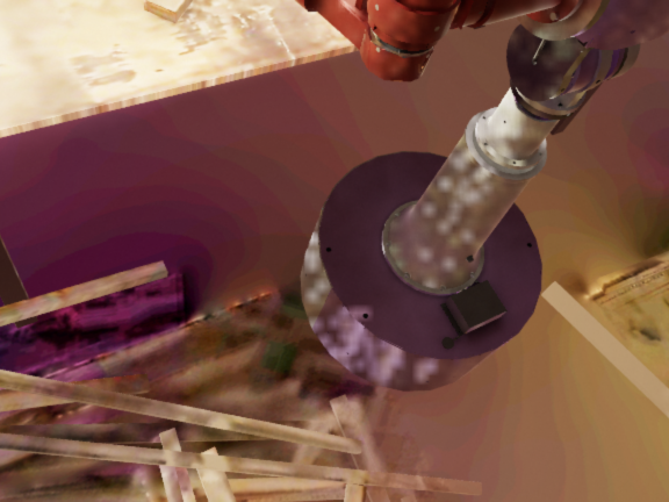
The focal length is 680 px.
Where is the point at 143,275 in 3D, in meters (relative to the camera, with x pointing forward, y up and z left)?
(1.367, -0.050, 0.383)

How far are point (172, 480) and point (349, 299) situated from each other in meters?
0.531

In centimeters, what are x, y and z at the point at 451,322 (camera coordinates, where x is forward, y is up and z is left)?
(154.9, -16.2, -26.5)

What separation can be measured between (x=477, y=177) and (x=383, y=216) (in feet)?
1.342

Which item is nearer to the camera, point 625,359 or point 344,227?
point 344,227

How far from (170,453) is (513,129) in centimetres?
91.9

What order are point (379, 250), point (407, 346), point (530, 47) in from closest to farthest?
point (530, 47) < point (407, 346) < point (379, 250)

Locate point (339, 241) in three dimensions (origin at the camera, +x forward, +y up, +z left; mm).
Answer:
(1590, 23, -12)

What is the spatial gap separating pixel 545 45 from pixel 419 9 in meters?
0.366

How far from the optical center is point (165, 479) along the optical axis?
1400mm

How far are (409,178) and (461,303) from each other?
1.199 feet

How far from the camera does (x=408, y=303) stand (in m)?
1.551

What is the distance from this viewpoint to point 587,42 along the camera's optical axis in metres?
0.928

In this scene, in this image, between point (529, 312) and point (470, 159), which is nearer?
point (470, 159)

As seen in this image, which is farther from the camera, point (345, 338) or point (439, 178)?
point (345, 338)

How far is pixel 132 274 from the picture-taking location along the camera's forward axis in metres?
1.362

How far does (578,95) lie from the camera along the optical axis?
1085 millimetres

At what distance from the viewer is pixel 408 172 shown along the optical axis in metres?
1.725

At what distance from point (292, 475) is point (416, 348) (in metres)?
0.385

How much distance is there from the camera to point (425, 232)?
4.842 ft

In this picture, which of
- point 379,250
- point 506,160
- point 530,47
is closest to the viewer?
point 530,47

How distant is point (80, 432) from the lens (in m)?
1.440

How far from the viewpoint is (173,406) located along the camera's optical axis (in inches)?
53.48
